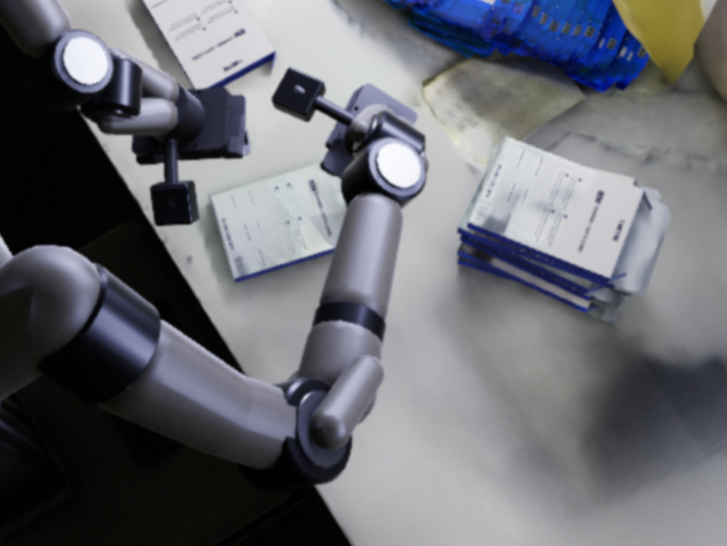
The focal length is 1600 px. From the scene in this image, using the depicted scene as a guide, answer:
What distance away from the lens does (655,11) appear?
1666mm

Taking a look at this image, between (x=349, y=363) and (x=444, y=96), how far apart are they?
53.2cm

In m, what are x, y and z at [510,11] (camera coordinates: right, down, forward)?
(0.162, -0.288, 1.756)

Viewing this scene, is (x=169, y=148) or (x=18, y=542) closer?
(x=169, y=148)

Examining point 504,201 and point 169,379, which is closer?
point 169,379

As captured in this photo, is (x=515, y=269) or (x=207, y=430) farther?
(x=515, y=269)

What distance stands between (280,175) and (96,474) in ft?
2.279

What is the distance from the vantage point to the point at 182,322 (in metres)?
2.304

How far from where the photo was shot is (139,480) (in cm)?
224.8

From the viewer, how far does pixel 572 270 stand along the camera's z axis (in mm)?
1611

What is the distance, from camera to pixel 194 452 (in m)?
2.257

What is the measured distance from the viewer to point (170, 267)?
234.4 cm

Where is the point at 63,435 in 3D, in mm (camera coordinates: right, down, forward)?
(-425, 229, 2264)

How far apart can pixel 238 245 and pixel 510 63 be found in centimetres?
37.2

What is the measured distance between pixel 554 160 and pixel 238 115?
12.80 inches

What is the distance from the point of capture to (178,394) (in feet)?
3.890

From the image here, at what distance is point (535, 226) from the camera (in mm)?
1595
